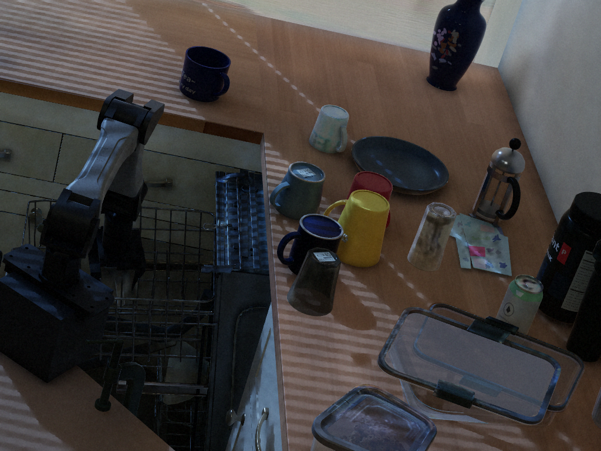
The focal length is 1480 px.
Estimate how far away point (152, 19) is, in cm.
351.5
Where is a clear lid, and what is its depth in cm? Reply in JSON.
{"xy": [450, 357], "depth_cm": 251.4}
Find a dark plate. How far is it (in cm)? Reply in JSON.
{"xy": [371, 154], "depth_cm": 321.4}
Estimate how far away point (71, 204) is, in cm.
246.5
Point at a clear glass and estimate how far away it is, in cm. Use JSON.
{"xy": [318, 299], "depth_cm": 263.0}
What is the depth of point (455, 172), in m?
3.259
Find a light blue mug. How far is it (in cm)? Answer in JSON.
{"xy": [308, 182], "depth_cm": 287.1}
